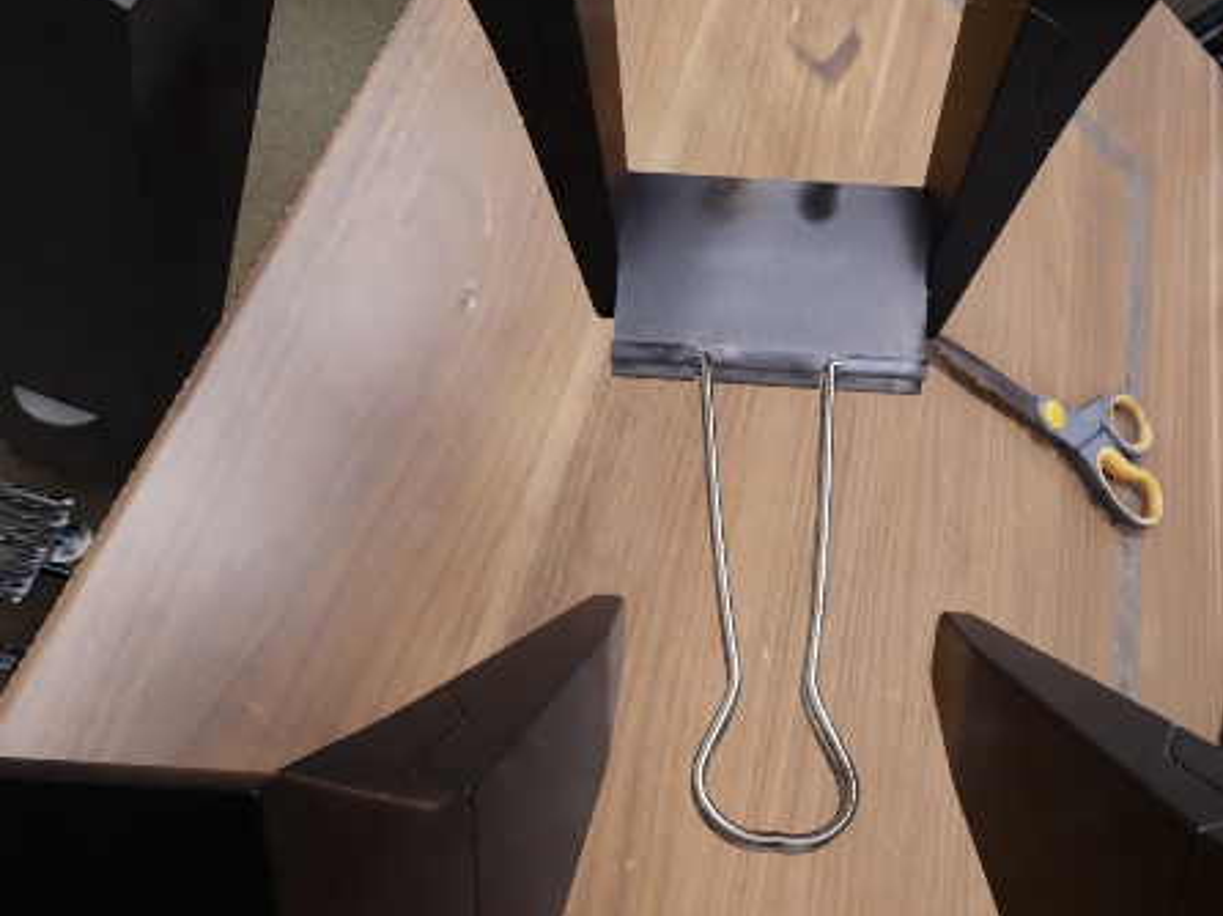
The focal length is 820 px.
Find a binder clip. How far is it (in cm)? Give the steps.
Location: (755, 242)
Edges: (740, 849), (778, 178)
Apparent size = √((778 − 740)² + (849 − 178)²) = 672 px
Actual size ≈ 10.0 cm
Depth = focal length × actual size ÷ apparent size = 820 × 10.0 ÷ 672 = 12.2 cm
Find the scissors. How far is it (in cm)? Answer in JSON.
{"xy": [1084, 437], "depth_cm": 47.2}
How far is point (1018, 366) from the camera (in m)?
0.48
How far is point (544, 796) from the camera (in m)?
0.07
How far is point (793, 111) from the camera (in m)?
0.42
